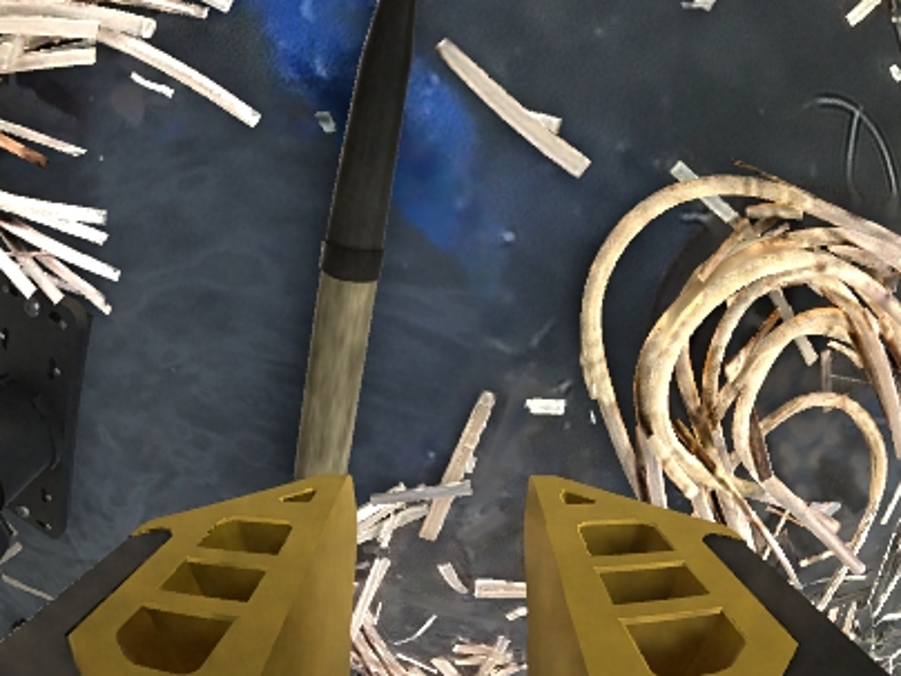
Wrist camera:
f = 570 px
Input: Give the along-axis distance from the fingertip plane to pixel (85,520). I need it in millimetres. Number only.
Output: 162
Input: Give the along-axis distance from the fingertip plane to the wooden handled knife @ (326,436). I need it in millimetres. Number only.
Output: 137
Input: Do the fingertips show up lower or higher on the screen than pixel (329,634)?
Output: higher
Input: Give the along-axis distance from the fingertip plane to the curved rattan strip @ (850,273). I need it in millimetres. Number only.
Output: 124
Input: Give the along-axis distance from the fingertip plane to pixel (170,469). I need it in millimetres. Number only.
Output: 165
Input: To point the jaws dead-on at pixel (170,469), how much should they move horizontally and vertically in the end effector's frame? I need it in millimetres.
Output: left 174, then down 156
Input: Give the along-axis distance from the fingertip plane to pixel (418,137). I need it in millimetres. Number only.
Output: 182
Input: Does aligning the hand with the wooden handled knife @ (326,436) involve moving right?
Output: no
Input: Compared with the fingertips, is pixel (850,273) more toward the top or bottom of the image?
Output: top
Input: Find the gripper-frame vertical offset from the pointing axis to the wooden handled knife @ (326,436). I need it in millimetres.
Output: down 99
